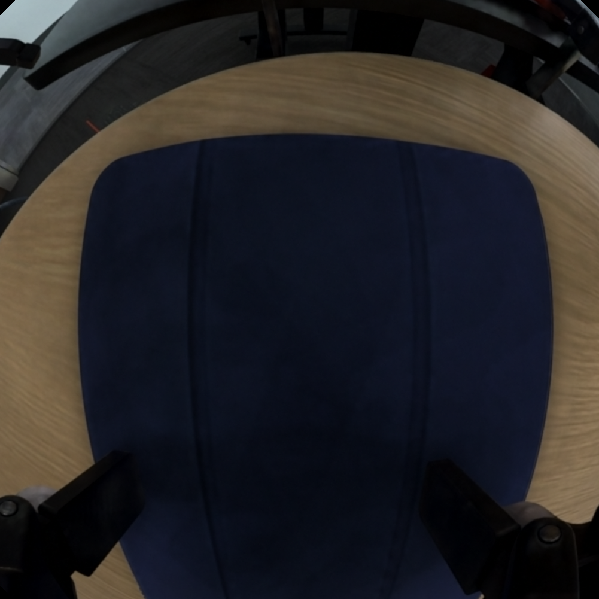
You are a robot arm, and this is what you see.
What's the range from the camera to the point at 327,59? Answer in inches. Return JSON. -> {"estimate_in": 4.3}
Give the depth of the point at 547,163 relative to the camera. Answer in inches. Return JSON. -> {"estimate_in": 4.1}
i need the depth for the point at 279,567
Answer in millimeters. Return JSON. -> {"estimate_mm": 80}
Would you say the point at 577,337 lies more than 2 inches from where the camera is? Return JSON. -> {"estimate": true}
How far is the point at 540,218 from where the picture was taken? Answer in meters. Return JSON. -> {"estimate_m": 0.086}
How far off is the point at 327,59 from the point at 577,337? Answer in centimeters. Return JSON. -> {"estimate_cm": 19.4}
